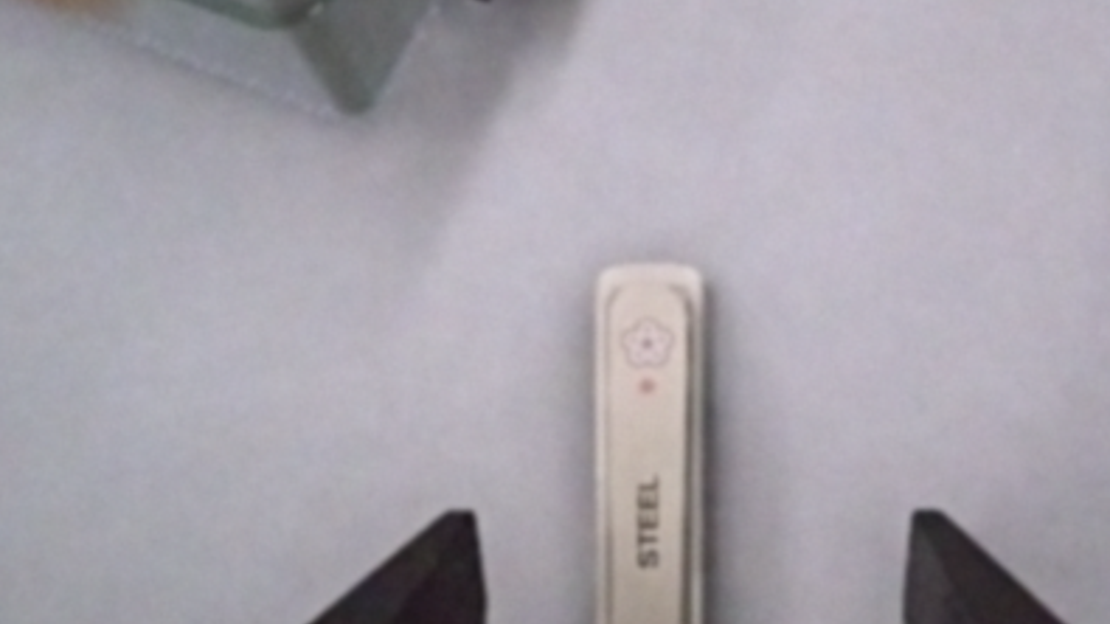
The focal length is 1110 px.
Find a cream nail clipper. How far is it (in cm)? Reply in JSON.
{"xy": [650, 473], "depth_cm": 13.7}
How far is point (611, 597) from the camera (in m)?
0.135
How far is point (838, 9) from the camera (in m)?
0.172
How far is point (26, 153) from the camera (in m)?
0.163
